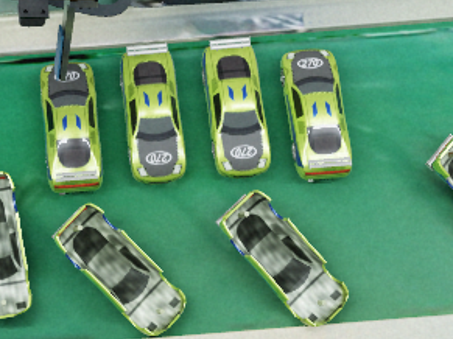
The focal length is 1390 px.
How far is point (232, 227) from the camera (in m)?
1.33
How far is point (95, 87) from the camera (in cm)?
142.5
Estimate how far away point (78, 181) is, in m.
1.36
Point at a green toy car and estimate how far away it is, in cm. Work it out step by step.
Pixel: (240, 114)
Opposite edges: (226, 38), (244, 177)
Apparent span = √((244 − 226)² + (177 − 38)²) = 140 px
Actual span ≈ 14.1 cm
Distance = focal length × actual span ÷ apparent span = 1390 × 14.1 ÷ 140 = 140.0 cm
